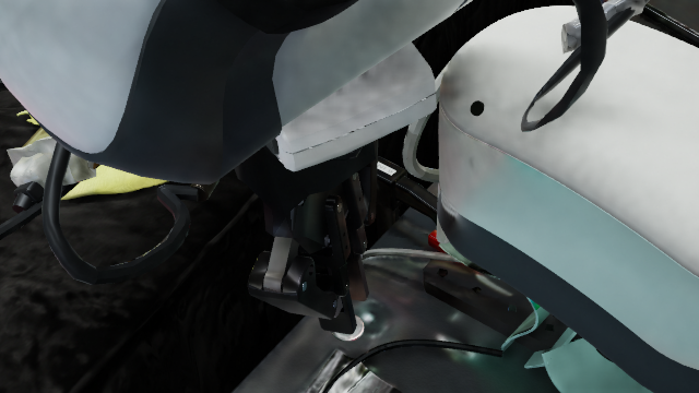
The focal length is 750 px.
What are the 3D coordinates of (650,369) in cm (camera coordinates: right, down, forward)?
(12.0, 6.9, 29.9)

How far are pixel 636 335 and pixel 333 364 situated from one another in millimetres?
208

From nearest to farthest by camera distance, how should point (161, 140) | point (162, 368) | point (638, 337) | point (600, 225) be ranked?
point (161, 140) → point (600, 225) → point (638, 337) → point (162, 368)

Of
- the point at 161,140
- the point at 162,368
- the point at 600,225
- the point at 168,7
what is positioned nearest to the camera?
the point at 168,7

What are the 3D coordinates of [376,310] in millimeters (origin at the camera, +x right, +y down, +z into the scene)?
(17, 73, 482)

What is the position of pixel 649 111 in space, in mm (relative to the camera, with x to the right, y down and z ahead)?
(105, -30, 264)

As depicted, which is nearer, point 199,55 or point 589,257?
point 199,55

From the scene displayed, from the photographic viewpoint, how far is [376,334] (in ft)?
1.54

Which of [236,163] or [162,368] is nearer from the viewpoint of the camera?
[236,163]

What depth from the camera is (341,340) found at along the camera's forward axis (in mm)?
465

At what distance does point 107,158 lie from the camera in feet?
0.56

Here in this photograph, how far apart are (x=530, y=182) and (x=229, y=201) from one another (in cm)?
22.2

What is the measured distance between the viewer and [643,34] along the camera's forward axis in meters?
0.29

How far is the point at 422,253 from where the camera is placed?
1.561 feet

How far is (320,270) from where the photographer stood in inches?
21.92

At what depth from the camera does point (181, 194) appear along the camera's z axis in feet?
0.95

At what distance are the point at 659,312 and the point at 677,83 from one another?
0.272ft

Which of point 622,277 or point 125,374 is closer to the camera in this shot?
point 622,277

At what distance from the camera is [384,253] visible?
49.2 centimetres

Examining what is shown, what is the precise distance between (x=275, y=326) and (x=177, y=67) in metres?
0.41

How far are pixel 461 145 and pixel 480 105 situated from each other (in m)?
0.02

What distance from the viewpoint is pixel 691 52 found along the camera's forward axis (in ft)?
0.92

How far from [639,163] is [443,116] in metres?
0.08
